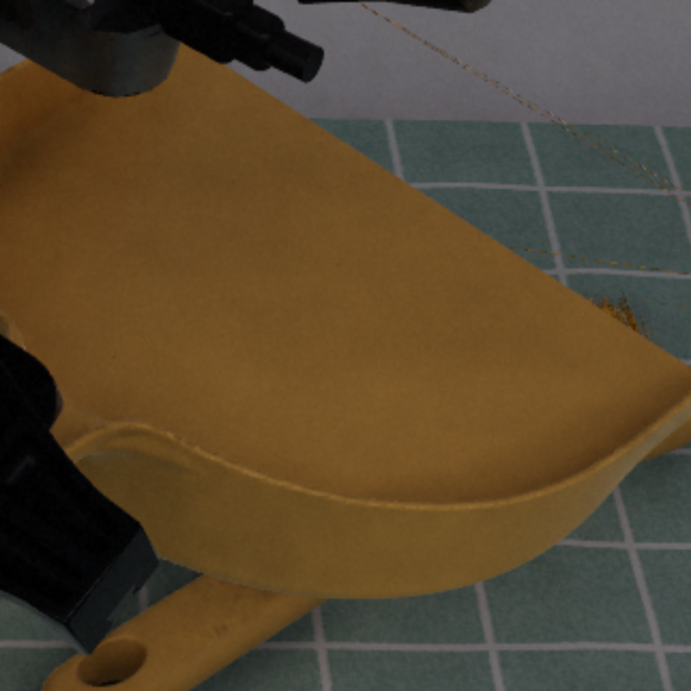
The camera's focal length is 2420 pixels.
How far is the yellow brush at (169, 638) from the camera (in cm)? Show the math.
Physical span ~ 2.4 cm
Edges: (148, 607), (199, 684)
Span in pixels = sqrt((199 - 148)**2 + (684 - 607)**2) = 92 px
Depth = focal length * physical span / span in pixels = 2420 * 2.4 / 92 = 63.1 cm
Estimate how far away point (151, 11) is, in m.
0.38
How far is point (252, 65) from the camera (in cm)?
37.3
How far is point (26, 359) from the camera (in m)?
0.41
